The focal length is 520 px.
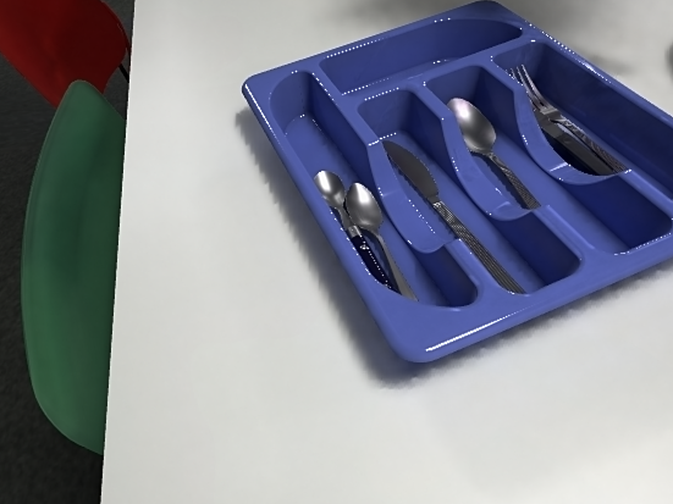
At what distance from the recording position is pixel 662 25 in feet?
1.900

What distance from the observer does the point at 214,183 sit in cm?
48.8

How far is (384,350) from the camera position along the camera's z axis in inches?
14.09

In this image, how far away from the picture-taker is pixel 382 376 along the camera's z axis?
34.6 centimetres

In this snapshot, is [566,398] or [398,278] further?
[398,278]

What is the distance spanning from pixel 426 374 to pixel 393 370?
0.021 meters

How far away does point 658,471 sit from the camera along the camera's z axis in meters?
0.294

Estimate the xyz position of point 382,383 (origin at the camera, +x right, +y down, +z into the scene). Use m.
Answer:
(0.030, 0.087, 0.342)

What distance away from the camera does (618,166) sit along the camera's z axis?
0.438 meters

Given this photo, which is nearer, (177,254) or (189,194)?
(177,254)

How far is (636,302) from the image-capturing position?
1.196 ft

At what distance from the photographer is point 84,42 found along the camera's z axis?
1031mm

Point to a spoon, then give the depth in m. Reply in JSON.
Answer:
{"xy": [485, 134], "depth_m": 0.485}

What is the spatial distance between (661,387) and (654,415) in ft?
0.067

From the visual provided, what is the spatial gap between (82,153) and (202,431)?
38.2cm

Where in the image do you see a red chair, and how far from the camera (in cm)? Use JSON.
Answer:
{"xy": [42, 28], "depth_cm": 91.3}

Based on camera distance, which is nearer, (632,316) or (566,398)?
(566,398)

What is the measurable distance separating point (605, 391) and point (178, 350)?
0.928 ft

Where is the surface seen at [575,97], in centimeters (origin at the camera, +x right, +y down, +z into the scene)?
(21.3, -13.8, 48.2)

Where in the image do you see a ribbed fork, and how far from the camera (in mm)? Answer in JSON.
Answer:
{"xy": [616, 167], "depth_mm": 437}
